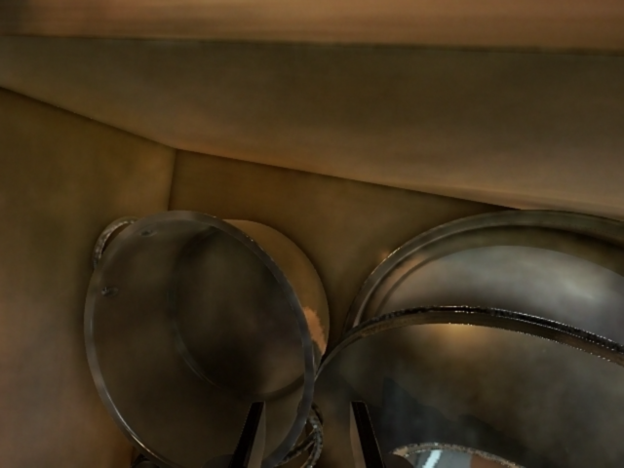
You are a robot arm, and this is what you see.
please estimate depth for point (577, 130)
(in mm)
62 millimeters.
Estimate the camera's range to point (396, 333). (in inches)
6.8 inches.
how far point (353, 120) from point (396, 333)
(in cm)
14.6 centimeters.
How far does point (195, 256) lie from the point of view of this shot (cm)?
28.6 centimeters.
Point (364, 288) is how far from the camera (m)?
0.209 meters.
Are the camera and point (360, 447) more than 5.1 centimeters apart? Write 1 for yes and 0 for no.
1
